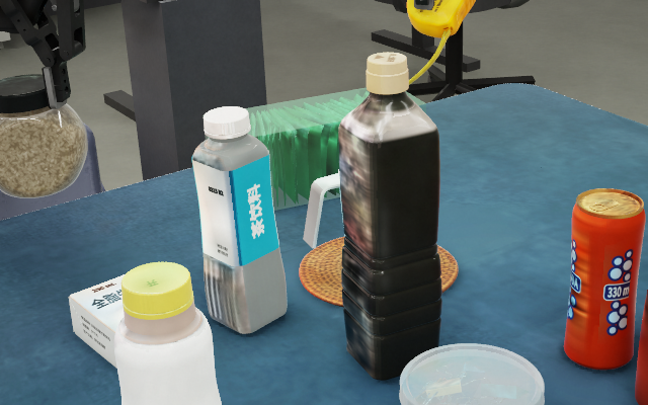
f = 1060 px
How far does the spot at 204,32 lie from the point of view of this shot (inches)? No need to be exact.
54 in
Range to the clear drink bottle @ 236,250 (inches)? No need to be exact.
36 in
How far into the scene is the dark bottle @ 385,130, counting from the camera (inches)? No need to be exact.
31 in
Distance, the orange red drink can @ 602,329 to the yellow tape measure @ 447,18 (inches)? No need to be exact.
18 in
